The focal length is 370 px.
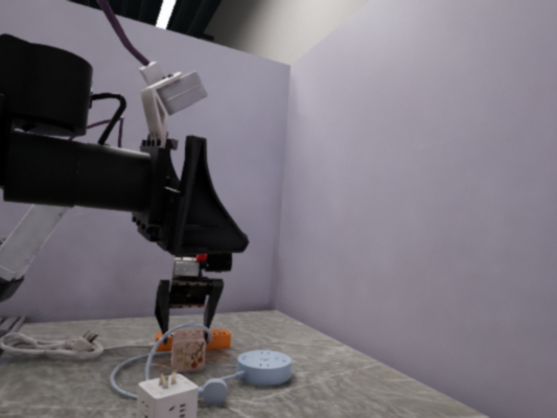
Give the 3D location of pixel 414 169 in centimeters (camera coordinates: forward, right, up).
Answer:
(76.1, 28.1, 8.1)

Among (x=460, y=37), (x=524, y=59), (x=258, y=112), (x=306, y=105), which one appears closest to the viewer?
(x=524, y=59)

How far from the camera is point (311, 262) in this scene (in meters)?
1.11

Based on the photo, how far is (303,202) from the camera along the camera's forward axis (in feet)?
3.89

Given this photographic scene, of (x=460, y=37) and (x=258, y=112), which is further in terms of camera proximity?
(x=258, y=112)

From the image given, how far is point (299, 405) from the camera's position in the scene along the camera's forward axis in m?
0.58

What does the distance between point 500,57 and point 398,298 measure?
48.3 centimetres

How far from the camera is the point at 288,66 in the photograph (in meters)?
1.34

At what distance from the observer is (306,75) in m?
1.23

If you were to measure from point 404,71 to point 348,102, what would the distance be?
0.21m

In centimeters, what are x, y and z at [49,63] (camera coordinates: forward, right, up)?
(29.5, -17.7, 11.3)

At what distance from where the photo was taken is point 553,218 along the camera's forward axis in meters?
0.51

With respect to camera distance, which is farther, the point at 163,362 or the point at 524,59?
the point at 163,362

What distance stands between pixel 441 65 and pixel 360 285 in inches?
20.15

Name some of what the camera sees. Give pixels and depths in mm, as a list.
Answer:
- pink cube socket (186, 347): 693 mm
- light blue round power socket (277, 368): 651 mm
- light blue plug (213, 395): 569 mm

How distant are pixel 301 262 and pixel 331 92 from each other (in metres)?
0.52

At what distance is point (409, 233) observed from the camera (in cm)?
76.1

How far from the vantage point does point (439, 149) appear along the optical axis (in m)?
0.71
